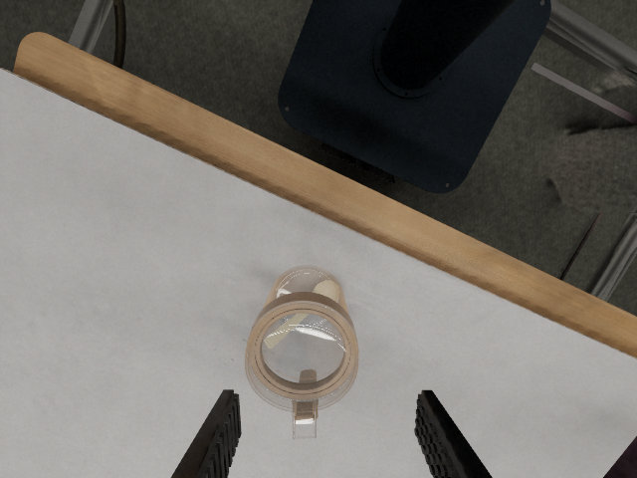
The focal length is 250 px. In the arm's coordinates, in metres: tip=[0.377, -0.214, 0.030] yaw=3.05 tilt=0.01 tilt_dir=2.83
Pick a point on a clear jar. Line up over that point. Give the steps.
Clear jar: pixel (293, 345)
Spot straight below the gripper: (324, 359)
Gap right in the picture ≈ -0.020 m
Gap up in the picture ≈ 0.010 m
Picture right, in the arm's axes = (cos(yaw), sin(yaw)) = (cos(3.05), sin(3.05)) = (-0.996, 0.091)
Picture up, in the arm's axes = (-sin(yaw), cos(yaw)) = (-0.091, -0.996)
Move = gap right × picture right + gap up × picture up = -0.020 × (-0.996, 0.091) + 0.010 × (-0.091, -0.996) = (0.019, -0.012) m
New position = tip + move = (0.377, -0.214) + (0.019, -0.012) = (0.396, -0.226) m
Length of the move = √(0.019² + (-0.012)²) = 0.022 m
Lined up already (within 0.02 m)? 0.022 ≥ 0.02, so no
